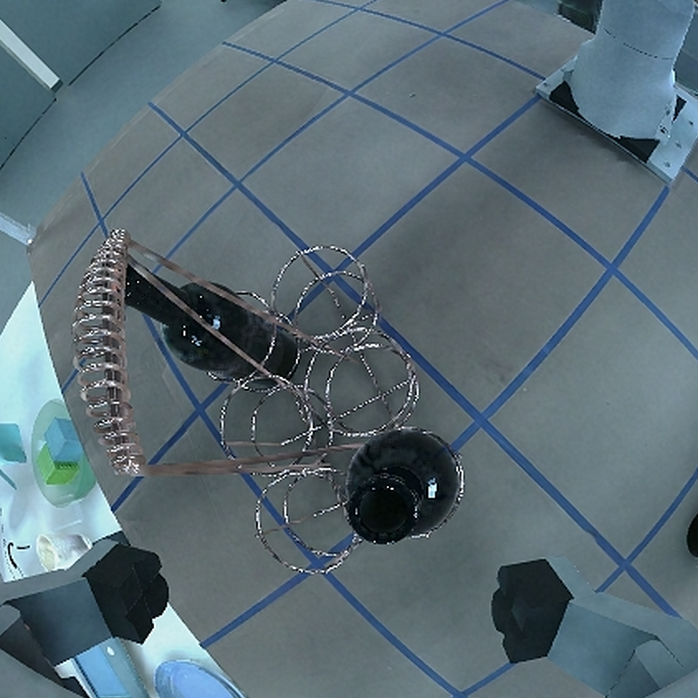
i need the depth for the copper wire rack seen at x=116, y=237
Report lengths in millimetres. Approximately 127 mm.
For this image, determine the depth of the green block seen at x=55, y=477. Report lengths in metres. Somewhere near 0.542 m.
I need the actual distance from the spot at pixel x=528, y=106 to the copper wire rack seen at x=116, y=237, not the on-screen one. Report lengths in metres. About 0.570 m, straight-line.
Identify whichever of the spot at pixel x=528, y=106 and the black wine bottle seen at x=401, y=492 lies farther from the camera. Looks like the spot at pixel x=528, y=106.
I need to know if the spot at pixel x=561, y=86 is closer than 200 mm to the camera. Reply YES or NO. NO
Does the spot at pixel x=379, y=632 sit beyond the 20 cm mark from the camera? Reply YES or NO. YES
